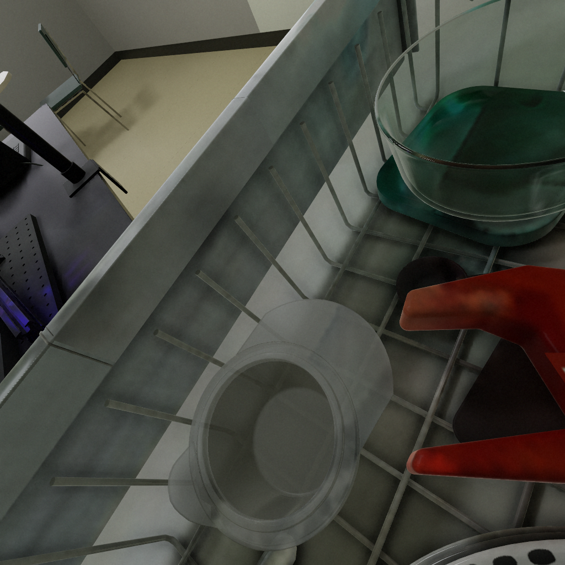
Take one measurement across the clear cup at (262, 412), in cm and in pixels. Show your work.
Actual span ≈ 9.1 cm
Edge pixels: (205, 387), (360, 455)
Span in the image = √((360 - 205)² + (455 - 387)²) = 169 px
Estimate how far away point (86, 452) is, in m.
0.156
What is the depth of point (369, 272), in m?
0.232
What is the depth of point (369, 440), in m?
0.180
